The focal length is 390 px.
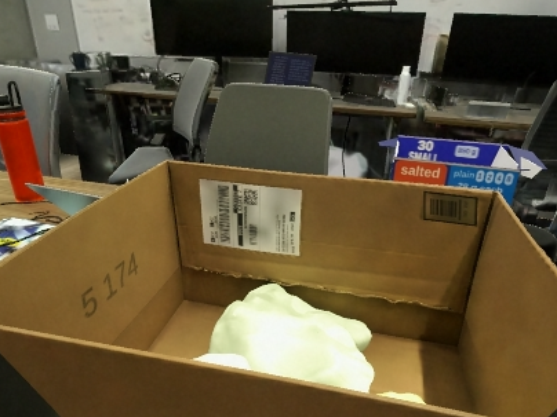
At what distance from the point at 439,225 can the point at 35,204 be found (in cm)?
104.1

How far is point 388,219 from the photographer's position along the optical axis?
531mm

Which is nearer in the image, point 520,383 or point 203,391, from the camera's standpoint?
point 203,391

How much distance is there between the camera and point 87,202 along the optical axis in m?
0.718

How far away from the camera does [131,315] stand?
52.1cm

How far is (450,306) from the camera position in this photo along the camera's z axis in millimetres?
563

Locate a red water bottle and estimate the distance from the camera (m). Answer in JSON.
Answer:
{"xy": [24, 165], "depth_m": 1.037}

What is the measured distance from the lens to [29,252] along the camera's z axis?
352 millimetres

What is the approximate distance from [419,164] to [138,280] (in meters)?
0.543

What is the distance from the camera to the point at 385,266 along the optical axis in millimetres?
557

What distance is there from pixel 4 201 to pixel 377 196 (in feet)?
3.464

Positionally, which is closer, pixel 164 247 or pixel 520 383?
pixel 520 383

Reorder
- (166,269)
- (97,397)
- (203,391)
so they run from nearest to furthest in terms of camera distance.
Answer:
(203,391), (97,397), (166,269)

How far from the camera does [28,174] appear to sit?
104.9cm

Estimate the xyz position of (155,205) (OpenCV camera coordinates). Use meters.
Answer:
(-0.173, -0.003, 0.551)

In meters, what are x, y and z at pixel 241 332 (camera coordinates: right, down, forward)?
(-0.047, 0.159, 0.501)

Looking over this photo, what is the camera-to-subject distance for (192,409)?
0.249 m

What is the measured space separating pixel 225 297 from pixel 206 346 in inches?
3.67
